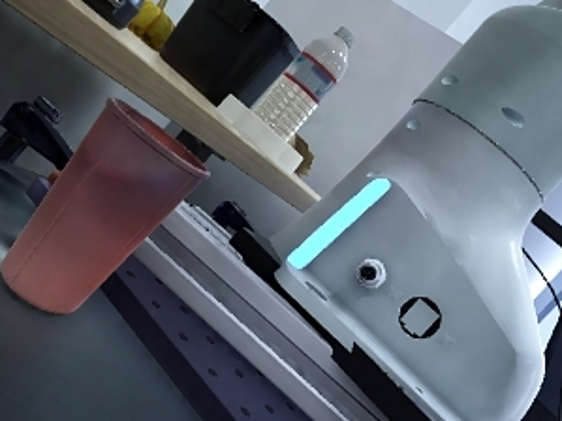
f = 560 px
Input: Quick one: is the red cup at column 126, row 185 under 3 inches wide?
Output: Yep.
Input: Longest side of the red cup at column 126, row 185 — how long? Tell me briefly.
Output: Best guess, 3.8 inches.
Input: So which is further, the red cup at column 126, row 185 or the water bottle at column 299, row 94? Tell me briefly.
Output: Looks like the water bottle.
